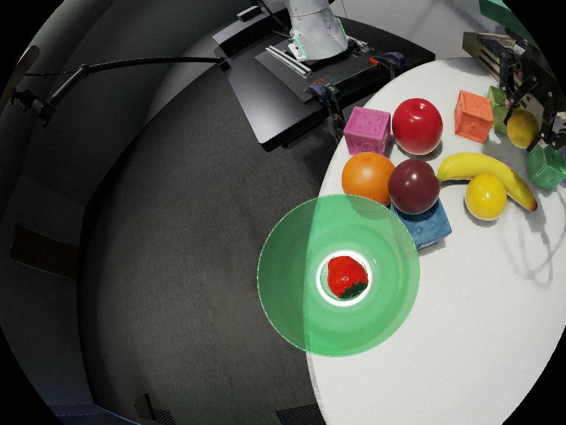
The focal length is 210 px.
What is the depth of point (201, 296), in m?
1.601
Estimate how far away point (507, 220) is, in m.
0.165
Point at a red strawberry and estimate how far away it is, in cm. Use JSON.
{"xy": [346, 279], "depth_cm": 20.2}
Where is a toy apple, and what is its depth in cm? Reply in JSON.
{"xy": [418, 128], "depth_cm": 20.3}
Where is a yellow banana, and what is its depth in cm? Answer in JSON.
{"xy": [449, 169], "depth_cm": 20.1}
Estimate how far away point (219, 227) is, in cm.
177.2
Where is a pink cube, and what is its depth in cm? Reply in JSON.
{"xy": [372, 133], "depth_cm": 23.9}
